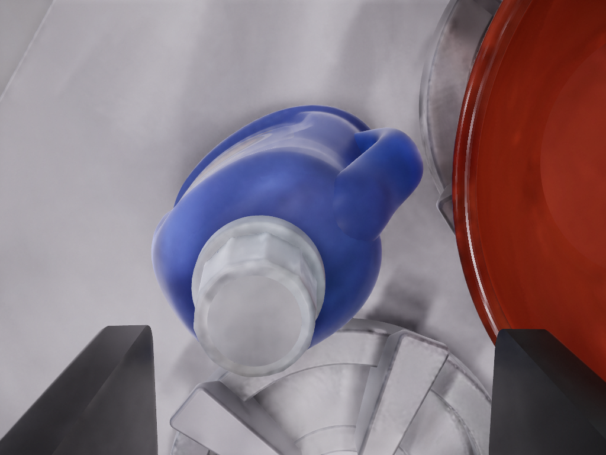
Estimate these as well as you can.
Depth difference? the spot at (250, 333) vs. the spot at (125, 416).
1.2 inches.

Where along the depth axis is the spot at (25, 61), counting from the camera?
8.4 inches.

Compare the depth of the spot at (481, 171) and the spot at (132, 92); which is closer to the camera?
The spot at (481, 171).

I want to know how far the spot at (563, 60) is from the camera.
7.4 inches.

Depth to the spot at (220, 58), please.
8.5 inches.

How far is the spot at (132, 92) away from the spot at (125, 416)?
6.5 inches.

